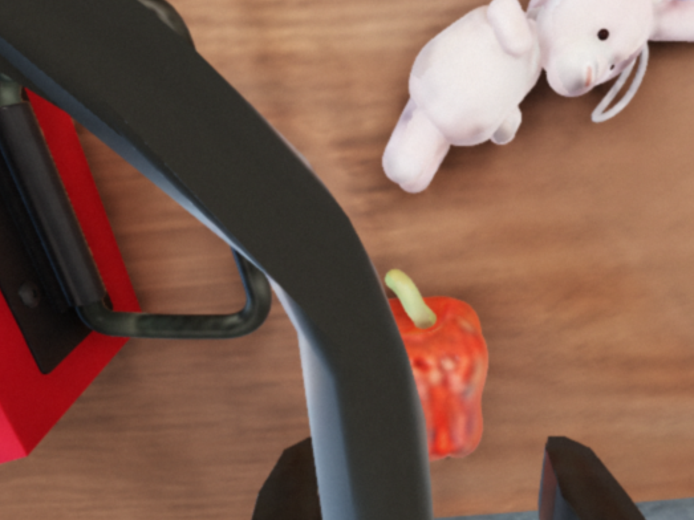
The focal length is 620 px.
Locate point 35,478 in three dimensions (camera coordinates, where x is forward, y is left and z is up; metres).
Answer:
(0.293, 0.141, -0.101)

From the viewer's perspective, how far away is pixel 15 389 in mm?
177

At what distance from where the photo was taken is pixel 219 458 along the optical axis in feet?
0.91

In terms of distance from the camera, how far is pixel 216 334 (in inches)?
8.00

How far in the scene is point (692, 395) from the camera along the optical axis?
0.795ft

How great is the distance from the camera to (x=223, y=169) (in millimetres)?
20

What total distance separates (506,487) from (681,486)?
0.08 m

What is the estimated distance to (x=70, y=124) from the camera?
0.749ft

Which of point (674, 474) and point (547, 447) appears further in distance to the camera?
point (674, 474)

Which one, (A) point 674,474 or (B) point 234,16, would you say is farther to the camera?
(A) point 674,474

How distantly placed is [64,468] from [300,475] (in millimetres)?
194

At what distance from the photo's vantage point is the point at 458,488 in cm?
27.2

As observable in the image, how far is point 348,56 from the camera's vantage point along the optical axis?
0.21 metres

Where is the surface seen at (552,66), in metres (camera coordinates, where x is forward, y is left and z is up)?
(0.174, -0.058, 0.053)

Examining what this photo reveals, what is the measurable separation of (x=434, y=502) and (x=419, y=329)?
0.11 meters

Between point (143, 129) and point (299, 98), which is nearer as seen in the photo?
point (143, 129)

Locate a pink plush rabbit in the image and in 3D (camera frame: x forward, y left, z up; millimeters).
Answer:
[461,86], at (181, -34, 49)

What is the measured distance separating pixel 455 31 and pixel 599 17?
0.04m
